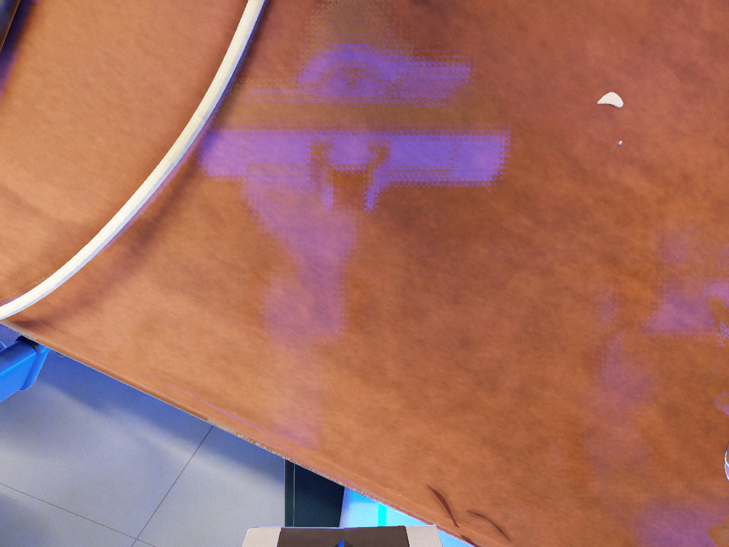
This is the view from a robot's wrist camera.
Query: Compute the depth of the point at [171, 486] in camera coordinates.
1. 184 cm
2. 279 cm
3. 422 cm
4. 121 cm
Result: 4
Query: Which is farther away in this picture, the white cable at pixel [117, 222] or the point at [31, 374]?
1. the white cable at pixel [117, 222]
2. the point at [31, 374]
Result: 2
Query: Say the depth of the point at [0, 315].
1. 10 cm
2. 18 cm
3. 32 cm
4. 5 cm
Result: 2
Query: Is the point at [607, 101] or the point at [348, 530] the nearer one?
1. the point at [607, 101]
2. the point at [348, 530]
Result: 2
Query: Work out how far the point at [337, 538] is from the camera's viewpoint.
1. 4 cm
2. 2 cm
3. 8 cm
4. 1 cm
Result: 3
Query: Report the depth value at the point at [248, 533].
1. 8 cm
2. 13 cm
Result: 1
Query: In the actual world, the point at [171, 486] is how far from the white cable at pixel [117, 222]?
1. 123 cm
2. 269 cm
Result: 1
